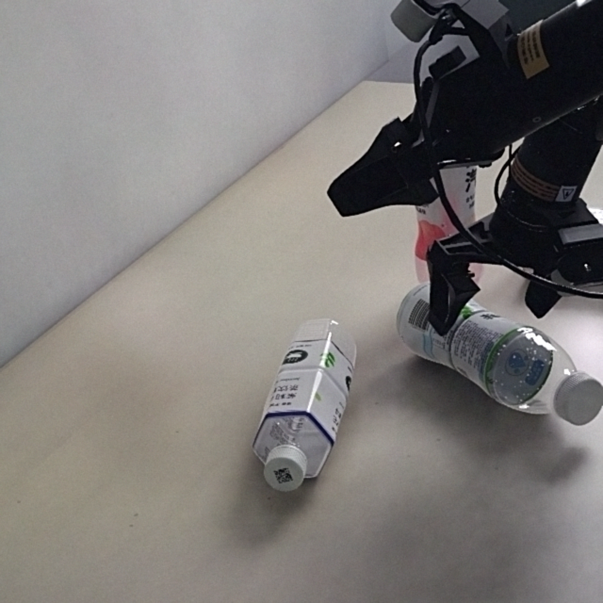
The clear bottle located at [530, 360] is at a depth of 1194 mm.
From the viewpoint of this photo, the spot at pixel [263, 499] is 1162 mm away.
The spot at pixel [185, 508] lies at roughly 1165 mm from the camera.
Relative to the camera, the spot at pixel [282, 366] sits at a depth of 1231 mm.
The spot at pixel [501, 212] lies at roughly 1183 mm from the camera.
From where the picture was taken, the spot at pixel [570, 188] is about 1148 mm away.
